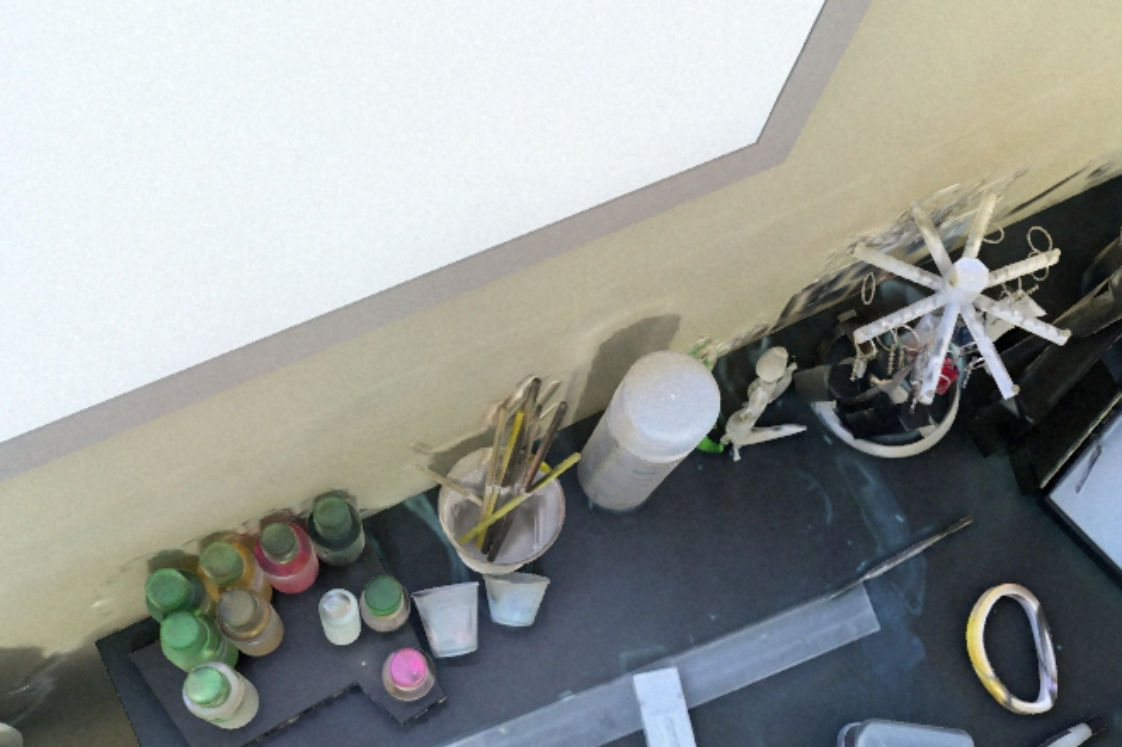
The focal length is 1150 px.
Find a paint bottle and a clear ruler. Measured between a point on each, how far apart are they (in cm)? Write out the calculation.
Paint bottle: pixel (280, 558), depth ≈ 77.0 cm
Clear ruler: pixel (540, 739), depth ≈ 87.1 cm
Gap in the image plane ≈ 21.9 cm
Depth gap = 87.1 - 77.0 = 10.1 cm
Straight-line distance = √(gap in the image plane² + depth gap²) = √(21.9² + 10.1²) = 24.1 cm
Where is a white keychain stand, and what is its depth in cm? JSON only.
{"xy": [957, 303], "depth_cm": 85.1}
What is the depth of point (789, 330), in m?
1.006
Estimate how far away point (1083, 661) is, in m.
0.968
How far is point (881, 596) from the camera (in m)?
0.953
